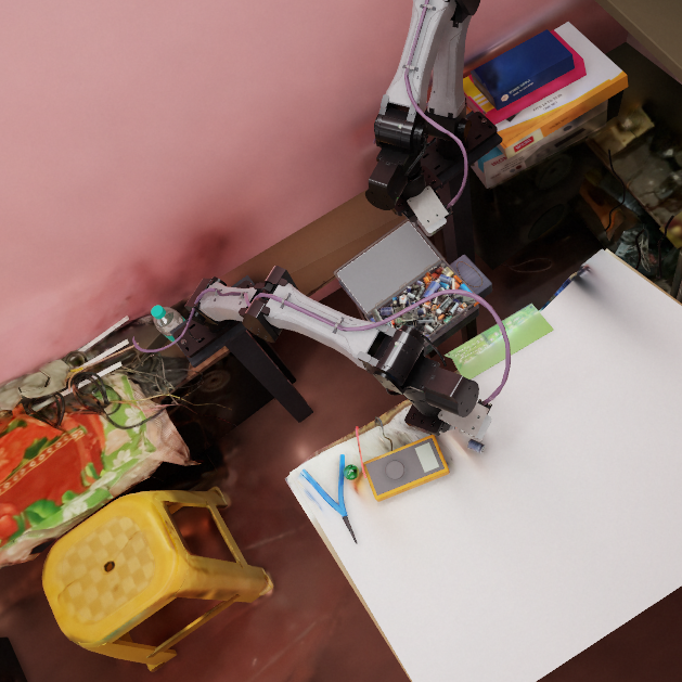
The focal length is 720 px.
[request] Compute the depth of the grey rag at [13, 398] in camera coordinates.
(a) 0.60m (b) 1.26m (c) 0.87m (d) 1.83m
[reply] (d) 1.83m
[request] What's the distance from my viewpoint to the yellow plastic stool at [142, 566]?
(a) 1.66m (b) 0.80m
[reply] (a) 1.66m
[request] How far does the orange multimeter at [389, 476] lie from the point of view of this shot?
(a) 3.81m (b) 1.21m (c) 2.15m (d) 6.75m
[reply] (b) 1.21m
